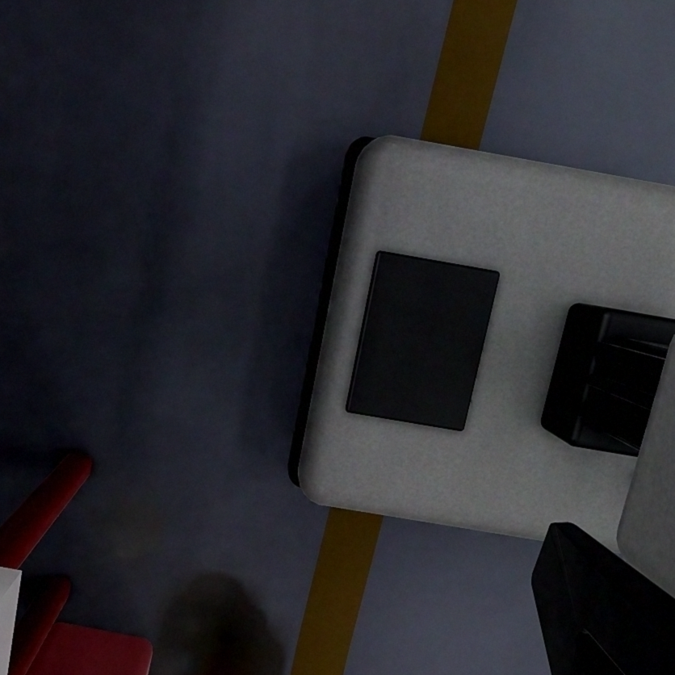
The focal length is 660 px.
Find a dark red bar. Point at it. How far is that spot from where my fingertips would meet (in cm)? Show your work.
Where the fingertips would meet: at (249, 548), depth ≈ 10.2 cm
Dark red bar: at (35, 520), depth ≈ 78.0 cm
Ahead = object depth - fingertip depth = 78.0 - 10.2 = 67.8 cm
Right of the fingertips ≈ -26.5 cm
Down from the fingertips ≈ 15.0 cm
Total distance = sqrt(ahead^2 + right^2 + down^2) = sqrt(67.8^2 + (-26.5)^2 + 15.0^2) = 74.3 cm
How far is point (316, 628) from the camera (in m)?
1.08
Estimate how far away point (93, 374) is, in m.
1.00
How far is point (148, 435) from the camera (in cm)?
102.1
